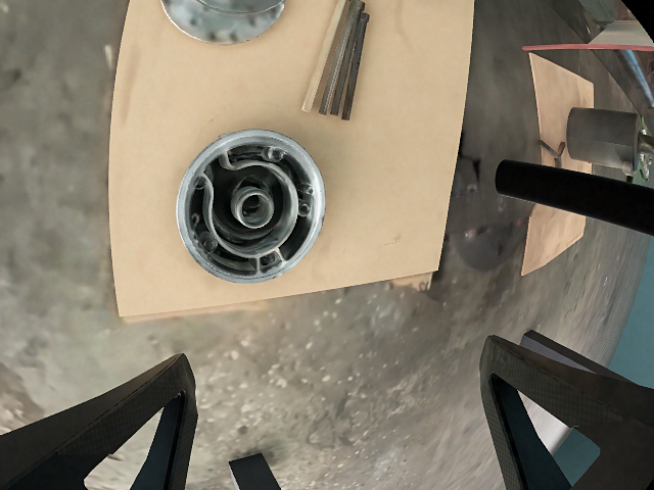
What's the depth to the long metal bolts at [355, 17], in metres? About 0.239 m.
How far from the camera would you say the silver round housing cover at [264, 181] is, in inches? About 9.6 in.
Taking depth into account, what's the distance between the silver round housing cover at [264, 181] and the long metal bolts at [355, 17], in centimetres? About 16.3 cm.
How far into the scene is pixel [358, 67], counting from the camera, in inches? About 10.0 in.
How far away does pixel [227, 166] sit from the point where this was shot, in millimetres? About 205 mm.
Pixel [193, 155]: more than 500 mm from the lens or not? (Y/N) N.
